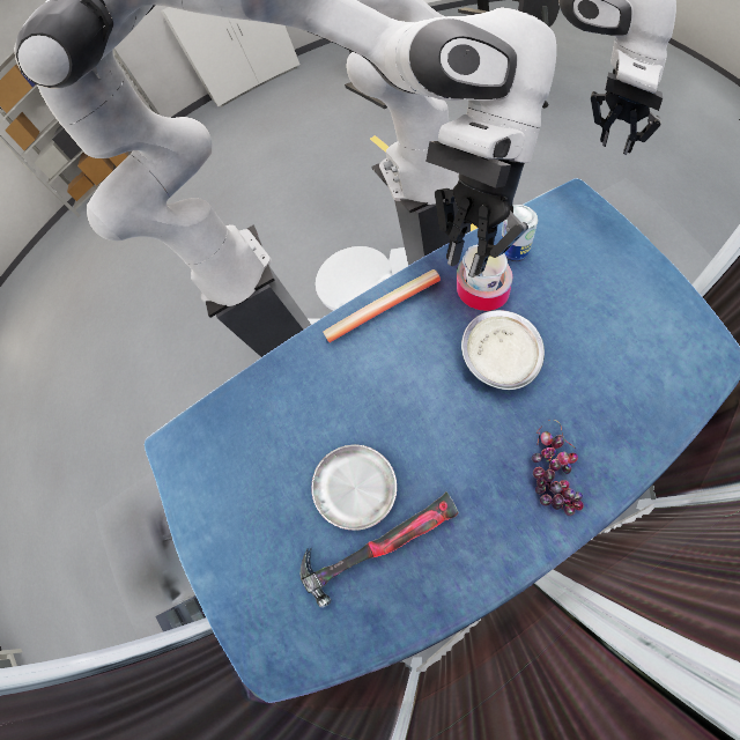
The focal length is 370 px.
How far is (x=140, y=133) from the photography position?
377 millimetres

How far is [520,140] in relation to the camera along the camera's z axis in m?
0.325

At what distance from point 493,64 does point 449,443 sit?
51.6cm

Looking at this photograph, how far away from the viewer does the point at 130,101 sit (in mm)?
330

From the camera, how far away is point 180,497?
0.630m

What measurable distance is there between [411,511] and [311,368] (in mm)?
307

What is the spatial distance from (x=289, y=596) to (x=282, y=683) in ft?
0.582

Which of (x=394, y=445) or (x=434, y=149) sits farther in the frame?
(x=394, y=445)

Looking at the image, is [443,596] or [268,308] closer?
[443,596]

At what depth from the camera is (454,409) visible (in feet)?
1.934

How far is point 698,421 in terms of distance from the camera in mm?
477

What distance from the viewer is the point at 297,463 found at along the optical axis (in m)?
0.611

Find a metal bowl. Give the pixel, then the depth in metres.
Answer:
[479, 323], 0.592 metres

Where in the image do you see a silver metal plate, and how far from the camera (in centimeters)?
(361, 482), 57.7 centimeters

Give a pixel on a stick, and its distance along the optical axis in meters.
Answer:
(383,305), 0.664 meters

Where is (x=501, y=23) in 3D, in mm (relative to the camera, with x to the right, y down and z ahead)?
(130, -344, 238)

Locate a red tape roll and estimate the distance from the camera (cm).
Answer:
(481, 300), 61.2 cm

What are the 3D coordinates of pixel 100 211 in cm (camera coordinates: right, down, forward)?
(-41.8, -24.6, 43.2)

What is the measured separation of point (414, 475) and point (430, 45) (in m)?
0.562

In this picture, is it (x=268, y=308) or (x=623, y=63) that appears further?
(x=268, y=308)

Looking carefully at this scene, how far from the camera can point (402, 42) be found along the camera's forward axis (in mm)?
268
